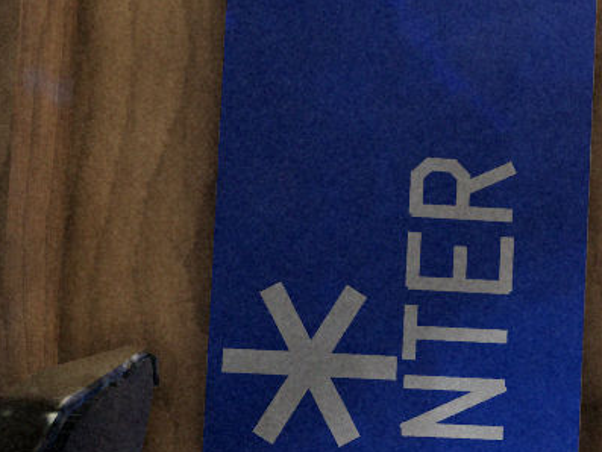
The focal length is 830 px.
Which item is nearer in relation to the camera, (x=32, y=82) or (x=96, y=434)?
(x=96, y=434)

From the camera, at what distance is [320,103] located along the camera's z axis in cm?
10.8

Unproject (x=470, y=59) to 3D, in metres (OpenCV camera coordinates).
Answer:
(0.022, -0.021, 0.109)

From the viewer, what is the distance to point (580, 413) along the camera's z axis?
0.103 meters

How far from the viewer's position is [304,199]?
107 millimetres

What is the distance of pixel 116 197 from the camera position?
113 millimetres

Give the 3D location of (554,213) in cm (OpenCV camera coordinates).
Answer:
(3.3, -0.2, 10.6)

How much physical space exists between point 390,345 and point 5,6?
0.059 metres

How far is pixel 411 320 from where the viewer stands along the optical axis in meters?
0.105

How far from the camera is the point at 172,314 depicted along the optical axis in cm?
11.1

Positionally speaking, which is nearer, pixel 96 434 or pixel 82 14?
pixel 96 434

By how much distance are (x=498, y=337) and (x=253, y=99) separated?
0.143 feet

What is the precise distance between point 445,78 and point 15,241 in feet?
0.183

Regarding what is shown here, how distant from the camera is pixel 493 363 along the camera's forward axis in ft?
0.341

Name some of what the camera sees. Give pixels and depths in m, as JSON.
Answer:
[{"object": "winter sign", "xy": [429, 279], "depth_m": 0.105}]

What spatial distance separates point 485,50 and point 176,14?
4.1cm

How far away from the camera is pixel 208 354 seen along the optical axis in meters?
0.105
